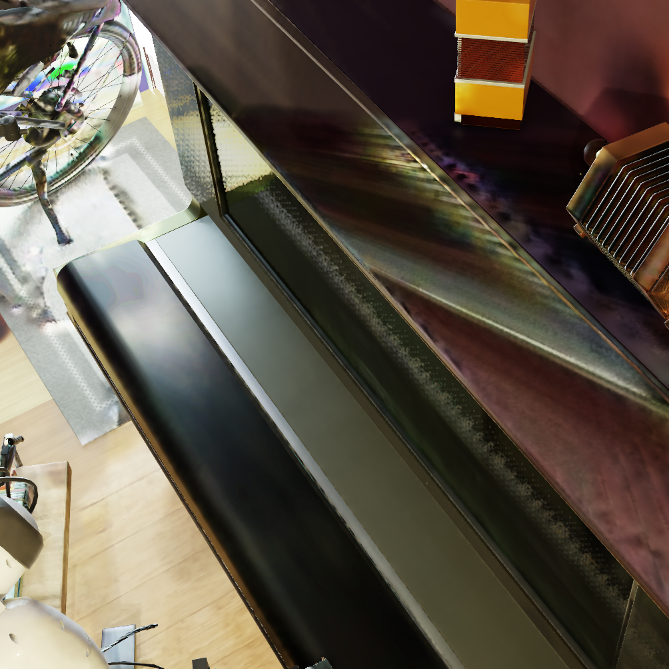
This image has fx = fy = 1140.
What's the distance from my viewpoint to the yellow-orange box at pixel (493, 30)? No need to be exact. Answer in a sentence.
The depth of the yellow-orange box at pixel (493, 30) is 1.6 m.
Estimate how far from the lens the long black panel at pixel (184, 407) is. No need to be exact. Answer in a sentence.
By my estimate, the long black panel at pixel (184, 407) is 2.0 m from the camera.
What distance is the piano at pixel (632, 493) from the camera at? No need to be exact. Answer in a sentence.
The distance from the camera to the piano at pixel (632, 493) is 1.3 m.
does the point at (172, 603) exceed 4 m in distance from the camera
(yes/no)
No.
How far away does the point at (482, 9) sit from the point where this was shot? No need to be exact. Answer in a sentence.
Looking through the camera, the point at (482, 9) is about 1.5 m away.
